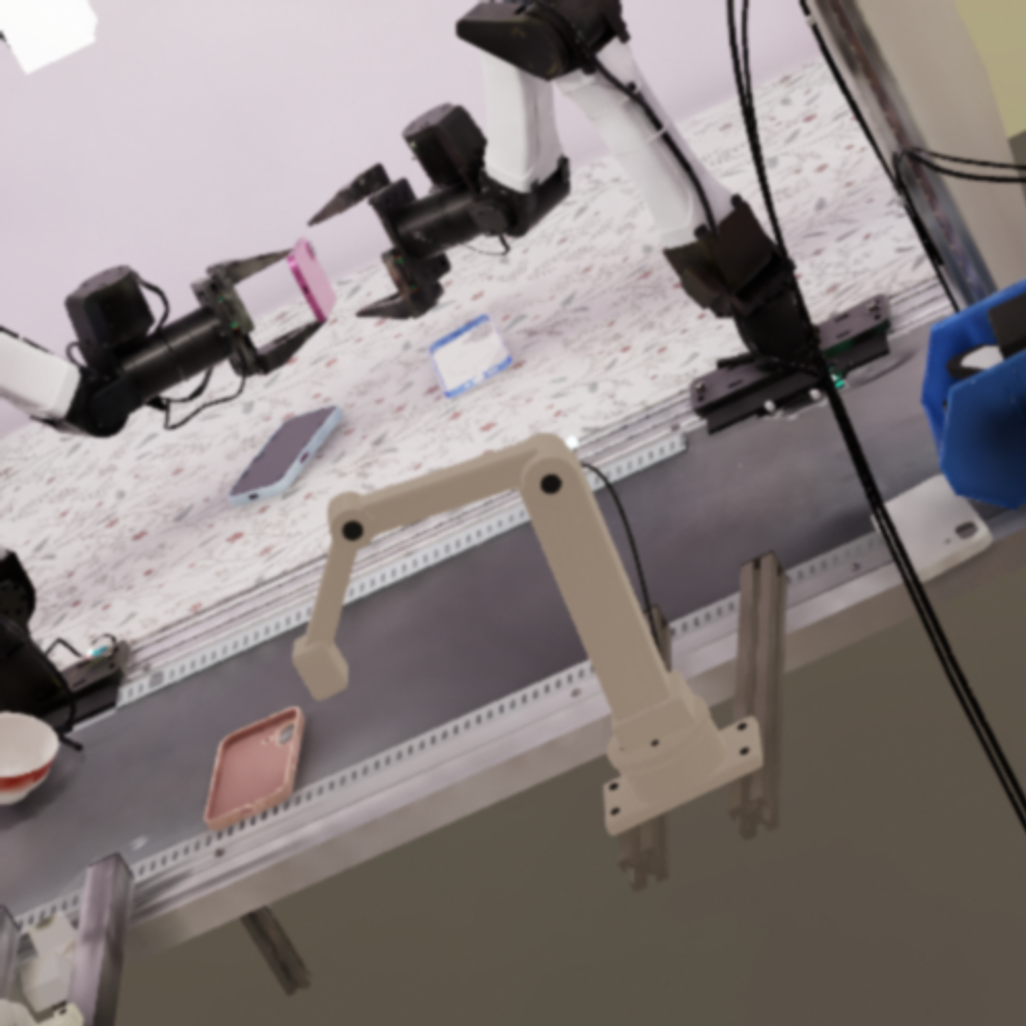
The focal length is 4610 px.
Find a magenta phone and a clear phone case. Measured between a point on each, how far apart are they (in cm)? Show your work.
Magenta phone: at (303, 262), depth ≈ 447.5 cm
Clear phone case: at (452, 367), depth ≈ 464.8 cm
Offset in the image plane ≈ 16.2 cm
Depth offset = 464.8 - 447.5 = 17.3 cm
Straight-line distance = sqrt(offset in the image plane^2 + depth offset^2) = sqrt(16.2^2 + 17.3^2) = 23.7 cm
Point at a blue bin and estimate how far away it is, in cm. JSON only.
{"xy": [1008, 423], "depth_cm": 377.4}
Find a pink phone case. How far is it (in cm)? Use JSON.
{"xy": [241, 757], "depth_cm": 408.1}
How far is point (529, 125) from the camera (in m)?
4.262
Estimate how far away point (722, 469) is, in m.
4.149
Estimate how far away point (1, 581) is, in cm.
432.2
